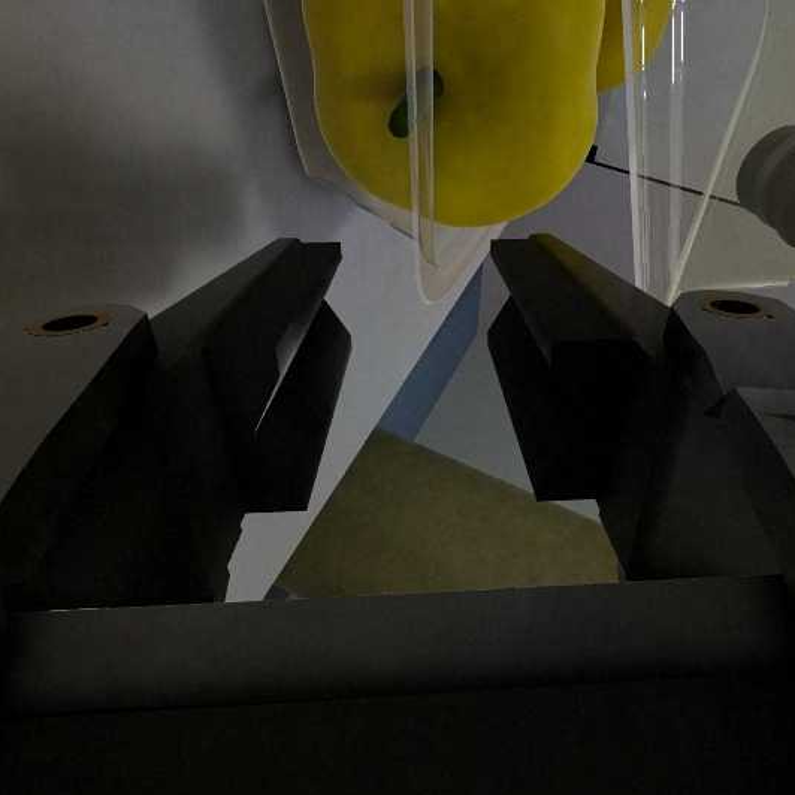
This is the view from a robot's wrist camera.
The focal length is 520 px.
1. Compute the left/right, up/down and forward/back components of the move to the spot at pixel (302,553), in the hand frame. Report lengths in meters. Reply in plain English.
That's 0.091 meters to the left, 0.237 meters down and 0.176 meters forward.
2. Hey, is the hand aimed at the spot at pixel (456,142) to within about 0.01 meters? Yes or no?
no
3. Distance, please: fingertips to the spot at pixel (573,11). Report lengths in meters. Reply in plain English.
Distance is 0.063 meters.
